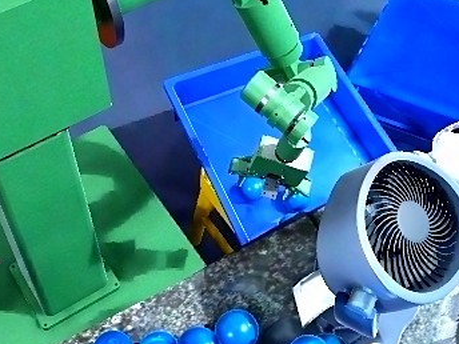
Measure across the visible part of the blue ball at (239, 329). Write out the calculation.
Physical span ≈ 6.0 cm
Endpoints: (219, 339), (256, 322)
Span in the image = sqrt((256 - 219)^2 + (339 - 322)^2) = 41 px
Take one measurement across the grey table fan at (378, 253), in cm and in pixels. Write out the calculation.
Physical span ≈ 31.1 cm
Endpoints: (316, 322), (449, 175)
Span in the image = sqrt((449 - 316)^2 + (322 - 175)^2) = 198 px
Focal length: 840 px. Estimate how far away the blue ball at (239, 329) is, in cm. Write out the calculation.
Distance = focal length * physical span / span in the image = 840 * 6.0 / 41 = 122.9 cm
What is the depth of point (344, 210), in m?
1.142
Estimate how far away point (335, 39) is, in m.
2.769
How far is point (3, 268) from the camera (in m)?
1.840
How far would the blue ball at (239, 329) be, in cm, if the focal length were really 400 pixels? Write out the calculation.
Distance = focal length * physical span / span in the image = 400 * 6.0 / 41 = 58.5 cm
